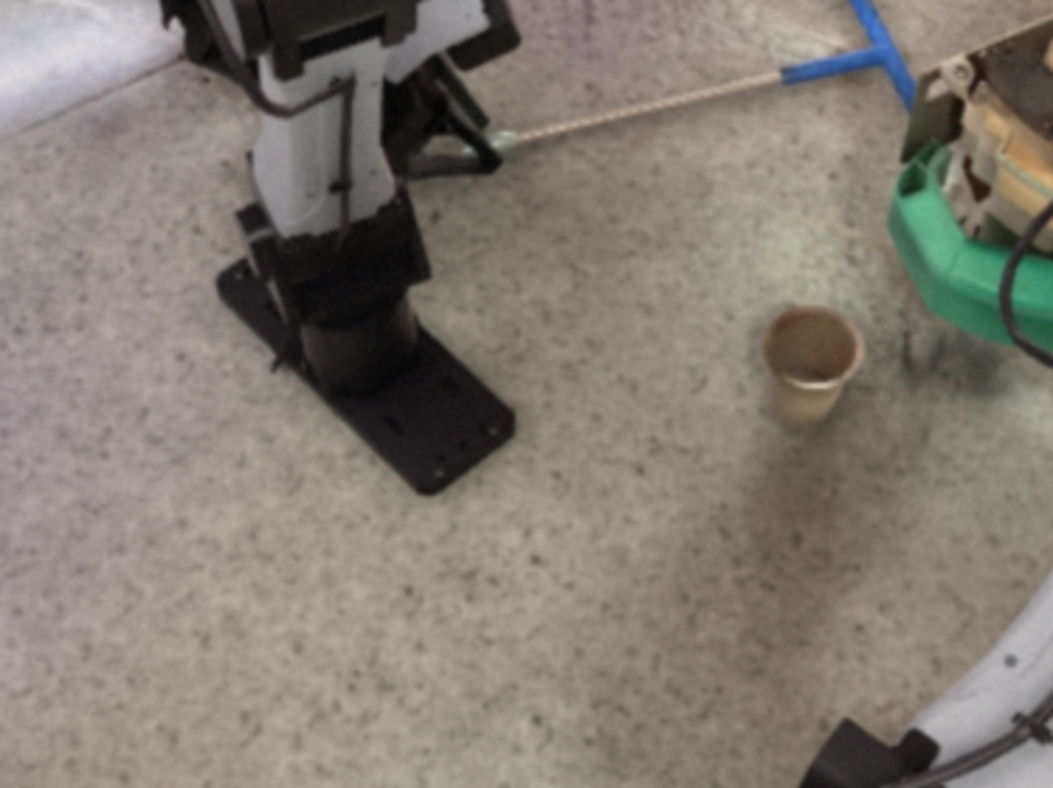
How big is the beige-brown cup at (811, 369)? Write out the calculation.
Real size ≈ 6.7 cm
Edge pixels: (809, 424), (815, 307)
Size in pixels = √((815 - 809)² + (424 - 307)²) = 117 px
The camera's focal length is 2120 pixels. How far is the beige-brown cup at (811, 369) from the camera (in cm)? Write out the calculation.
Distance = focal length · real size / size in pixels = 2120 · 6.7 / 117 = 121.4 cm
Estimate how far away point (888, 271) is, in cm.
128.5
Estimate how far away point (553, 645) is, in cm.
111.1
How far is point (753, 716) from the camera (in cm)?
109.0
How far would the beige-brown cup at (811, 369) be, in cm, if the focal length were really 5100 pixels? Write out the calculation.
Distance = focal length · real size / size in pixels = 5100 · 6.7 / 117 = 292.1 cm
